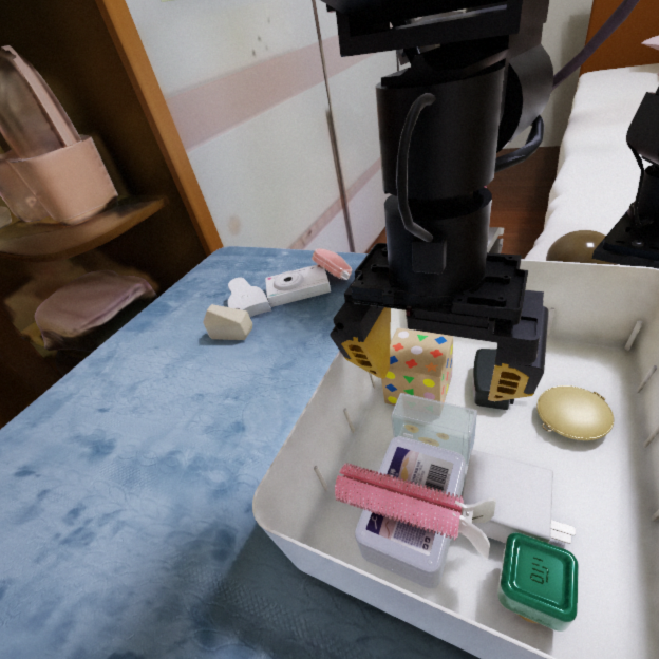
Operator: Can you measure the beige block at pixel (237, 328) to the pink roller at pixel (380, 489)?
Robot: 30.5 cm
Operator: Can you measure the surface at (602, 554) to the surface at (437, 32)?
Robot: 32.5 cm
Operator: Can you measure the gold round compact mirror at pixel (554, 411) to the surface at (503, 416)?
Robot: 4.2 cm
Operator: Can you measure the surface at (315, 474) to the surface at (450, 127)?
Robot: 26.2 cm
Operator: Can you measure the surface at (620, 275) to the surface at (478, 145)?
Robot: 27.2 cm
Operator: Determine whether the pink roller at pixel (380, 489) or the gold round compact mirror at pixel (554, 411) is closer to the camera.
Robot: the pink roller
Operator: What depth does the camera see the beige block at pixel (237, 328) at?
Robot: 50.5 cm
